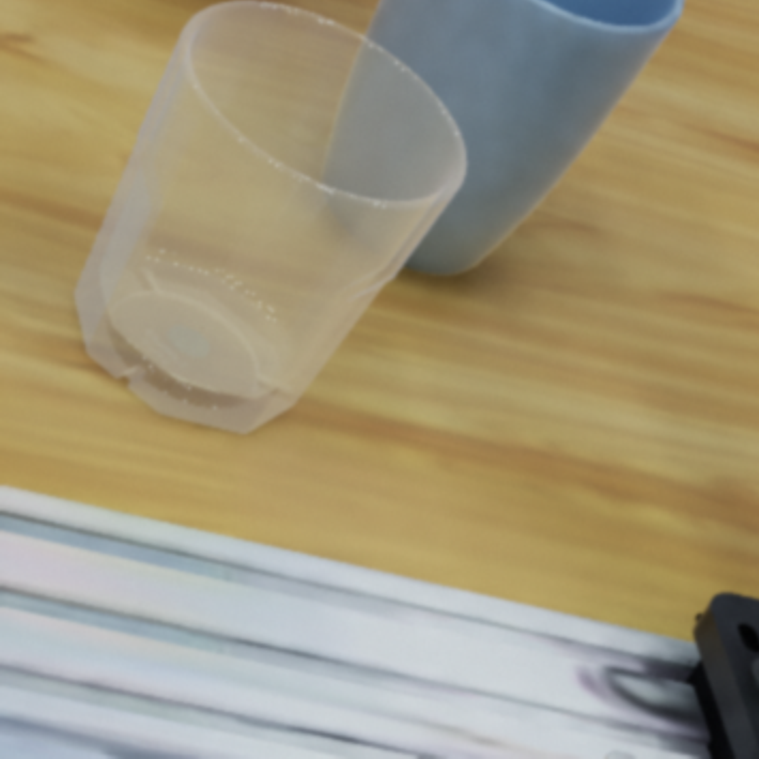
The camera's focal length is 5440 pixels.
Q1. Report the longest visible dimension of the clear cup at (319, 193). Measure in m. Roughly is fine. Leave out the unit.
A1. 0.1

Q2. What's the distance from my viewpoint to the clear cup at (319, 193) (m)? Roughly is fine. Leave out the unit.
A2. 1.4

Q3. I'm wondering whether the clear cup at (319, 193) is less wide than 0.04 m.
A3. No.

